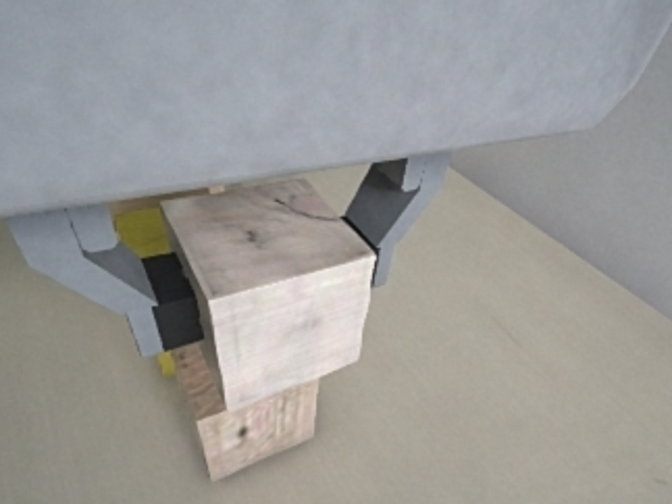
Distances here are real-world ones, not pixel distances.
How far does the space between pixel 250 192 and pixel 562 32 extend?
8.1cm

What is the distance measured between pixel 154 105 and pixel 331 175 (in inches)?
14.21

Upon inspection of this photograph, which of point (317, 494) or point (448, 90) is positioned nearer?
point (448, 90)

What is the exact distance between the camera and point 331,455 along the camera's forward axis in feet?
0.640

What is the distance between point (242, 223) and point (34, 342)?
19.6 cm

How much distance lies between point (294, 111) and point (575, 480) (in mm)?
220

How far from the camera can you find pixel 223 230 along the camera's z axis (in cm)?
10.5

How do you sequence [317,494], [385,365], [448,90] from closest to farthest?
[448,90]
[317,494]
[385,365]

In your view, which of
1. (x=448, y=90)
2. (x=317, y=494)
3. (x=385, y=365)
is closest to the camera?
(x=448, y=90)

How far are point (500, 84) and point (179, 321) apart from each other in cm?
8.7

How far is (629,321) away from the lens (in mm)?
290

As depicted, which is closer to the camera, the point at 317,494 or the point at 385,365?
the point at 317,494

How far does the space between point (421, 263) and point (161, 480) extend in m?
0.220

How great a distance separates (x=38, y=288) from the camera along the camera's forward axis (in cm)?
27.0

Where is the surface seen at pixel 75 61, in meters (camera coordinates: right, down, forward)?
(-0.031, -0.022, 0.058)

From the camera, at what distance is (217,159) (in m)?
0.073

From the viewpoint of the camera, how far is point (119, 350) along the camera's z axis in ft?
0.777

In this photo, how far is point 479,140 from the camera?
0.101m

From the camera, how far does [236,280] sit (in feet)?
0.298

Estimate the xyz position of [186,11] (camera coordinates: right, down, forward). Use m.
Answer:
(-0.018, -0.030, 0.061)

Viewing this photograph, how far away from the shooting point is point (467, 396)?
0.228m

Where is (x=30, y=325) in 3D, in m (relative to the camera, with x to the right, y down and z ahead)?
(-0.166, 0.043, 0.246)
